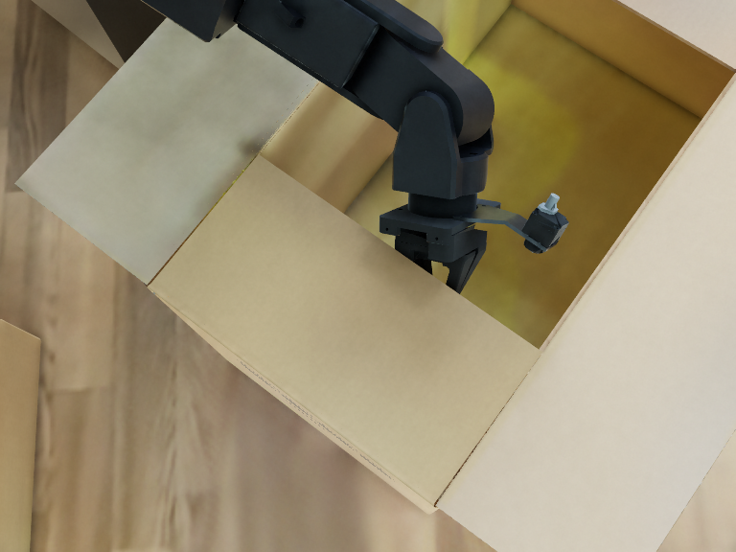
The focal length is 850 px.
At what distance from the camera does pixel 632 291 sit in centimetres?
68.7

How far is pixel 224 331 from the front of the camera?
0.705 m

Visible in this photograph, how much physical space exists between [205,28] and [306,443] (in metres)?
0.525

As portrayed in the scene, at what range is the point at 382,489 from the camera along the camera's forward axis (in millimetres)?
990

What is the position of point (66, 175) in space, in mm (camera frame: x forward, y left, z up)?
(745, 263, 87)

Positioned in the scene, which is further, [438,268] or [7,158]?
[7,158]

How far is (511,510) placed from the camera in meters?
0.635

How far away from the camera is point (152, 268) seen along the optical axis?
0.722 m

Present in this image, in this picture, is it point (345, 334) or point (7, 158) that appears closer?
point (345, 334)

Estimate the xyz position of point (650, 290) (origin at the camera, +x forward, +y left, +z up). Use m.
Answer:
(0.683, -0.226, -0.012)

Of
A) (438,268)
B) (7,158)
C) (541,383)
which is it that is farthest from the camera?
(7,158)

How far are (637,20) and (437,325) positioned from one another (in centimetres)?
53.7

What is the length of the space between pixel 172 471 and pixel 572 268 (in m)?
0.539

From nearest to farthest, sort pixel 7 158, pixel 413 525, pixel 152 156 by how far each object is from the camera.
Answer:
pixel 152 156 < pixel 413 525 < pixel 7 158

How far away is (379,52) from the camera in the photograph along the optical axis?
67.1cm

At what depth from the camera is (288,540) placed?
979mm

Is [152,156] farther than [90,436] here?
No

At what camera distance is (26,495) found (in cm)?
98.7

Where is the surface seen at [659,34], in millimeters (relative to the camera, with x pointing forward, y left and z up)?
(1009, -345, 286)

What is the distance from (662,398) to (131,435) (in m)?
0.639

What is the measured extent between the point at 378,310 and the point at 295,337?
2.81 inches

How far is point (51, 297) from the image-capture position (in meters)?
1.076

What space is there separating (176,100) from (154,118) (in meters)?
0.026
